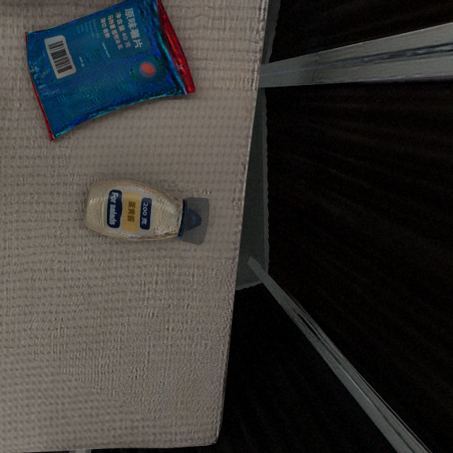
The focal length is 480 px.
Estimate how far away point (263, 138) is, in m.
1.179
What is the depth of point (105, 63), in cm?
53.1
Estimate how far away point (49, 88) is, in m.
0.535
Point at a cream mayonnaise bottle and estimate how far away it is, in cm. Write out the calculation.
Pixel: (144, 215)
Edge pixels: (85, 204), (183, 218)
Apparent size = sqrt((183 - 85)^2 + (218 - 204)^2) = 99 px
True size ≈ 11.6 cm
Depth = focal length * true size / apparent size = 480 * 11.6 / 99 = 56.2 cm
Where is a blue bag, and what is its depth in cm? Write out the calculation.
Pixel: (96, 71)
Edge pixels: (33, 88), (179, 40)
Apparent size = sqrt((179 - 33)^2 + (88 - 40)^2) = 154 px
True size ≈ 17.1 cm
Depth = focal length * true size / apparent size = 480 * 17.1 / 154 = 53.3 cm
